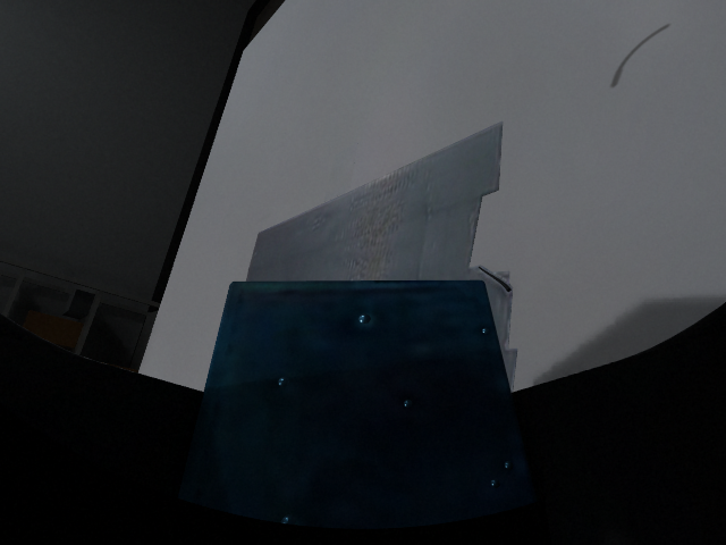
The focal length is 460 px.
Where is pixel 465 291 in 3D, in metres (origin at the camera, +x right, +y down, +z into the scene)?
(0.023, 0.004, 0.103)

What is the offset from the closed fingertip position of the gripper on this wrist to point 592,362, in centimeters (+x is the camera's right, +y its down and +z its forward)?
(9.7, 0.2, 8.0)

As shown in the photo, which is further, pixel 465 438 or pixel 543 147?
pixel 543 147

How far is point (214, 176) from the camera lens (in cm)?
77.7

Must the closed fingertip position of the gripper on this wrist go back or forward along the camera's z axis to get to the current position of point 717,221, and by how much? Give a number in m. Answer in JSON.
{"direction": "forward", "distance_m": 0.063}

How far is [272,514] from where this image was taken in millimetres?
73

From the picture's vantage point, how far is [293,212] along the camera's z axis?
1.572 ft

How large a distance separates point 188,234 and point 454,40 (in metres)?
0.568

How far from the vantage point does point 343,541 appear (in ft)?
0.052

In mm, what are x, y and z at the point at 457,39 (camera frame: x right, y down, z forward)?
(72, -177, 354)

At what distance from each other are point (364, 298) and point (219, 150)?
0.787m

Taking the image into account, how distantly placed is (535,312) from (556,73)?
0.464 ft

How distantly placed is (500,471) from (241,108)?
2.694 ft

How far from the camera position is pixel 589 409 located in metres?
0.062

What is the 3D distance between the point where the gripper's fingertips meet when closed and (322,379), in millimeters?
29

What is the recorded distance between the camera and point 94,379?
0.054 m

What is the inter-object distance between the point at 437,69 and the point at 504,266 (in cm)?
19.3

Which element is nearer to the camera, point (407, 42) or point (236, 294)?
point (236, 294)

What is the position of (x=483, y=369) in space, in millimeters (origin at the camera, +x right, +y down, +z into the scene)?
(23, 19, 90)

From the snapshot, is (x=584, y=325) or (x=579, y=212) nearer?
(x=584, y=325)

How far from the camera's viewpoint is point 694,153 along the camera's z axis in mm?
190

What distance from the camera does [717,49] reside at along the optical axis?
197mm

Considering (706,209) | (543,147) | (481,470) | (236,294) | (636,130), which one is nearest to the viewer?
(481,470)

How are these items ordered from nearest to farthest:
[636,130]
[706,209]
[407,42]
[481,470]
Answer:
[481,470], [706,209], [636,130], [407,42]

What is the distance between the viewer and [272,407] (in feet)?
0.279

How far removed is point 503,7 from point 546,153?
0.141 meters

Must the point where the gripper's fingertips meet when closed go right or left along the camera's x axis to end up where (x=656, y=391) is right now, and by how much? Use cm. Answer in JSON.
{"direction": "right", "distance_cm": 3.2}
